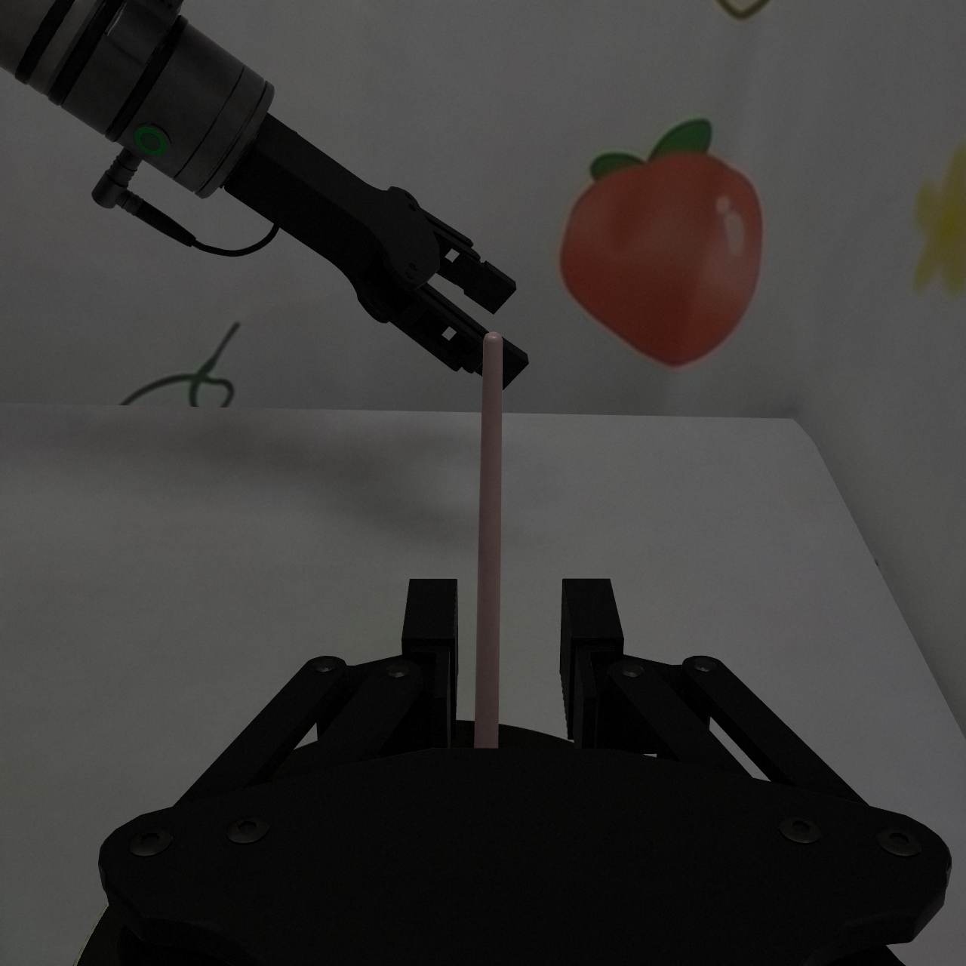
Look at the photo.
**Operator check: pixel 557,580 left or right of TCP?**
right

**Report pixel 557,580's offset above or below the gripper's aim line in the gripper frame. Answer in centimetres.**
17.7 centimeters down

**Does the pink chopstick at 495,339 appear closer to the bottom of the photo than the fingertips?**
nope

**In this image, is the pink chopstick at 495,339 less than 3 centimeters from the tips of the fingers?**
nope

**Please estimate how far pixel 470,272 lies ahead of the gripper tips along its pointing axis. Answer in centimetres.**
38.1 centimeters

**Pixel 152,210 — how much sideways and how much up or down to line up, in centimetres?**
14.8 centimeters to the left, 2.2 centimeters up

